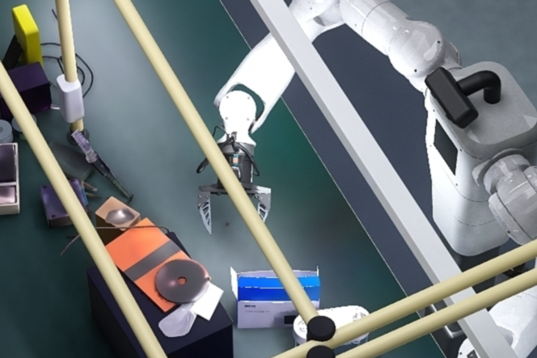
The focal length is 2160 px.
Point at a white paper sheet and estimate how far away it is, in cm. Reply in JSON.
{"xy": [207, 308], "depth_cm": 437.3}
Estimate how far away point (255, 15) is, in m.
6.041
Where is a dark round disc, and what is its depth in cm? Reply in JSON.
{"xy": [191, 269], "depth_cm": 441.9}
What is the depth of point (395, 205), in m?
3.937
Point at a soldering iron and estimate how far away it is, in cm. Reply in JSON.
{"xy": [100, 165], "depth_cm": 472.1}
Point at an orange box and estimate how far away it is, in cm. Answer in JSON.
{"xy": [158, 250], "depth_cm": 445.3}
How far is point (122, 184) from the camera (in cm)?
474.9
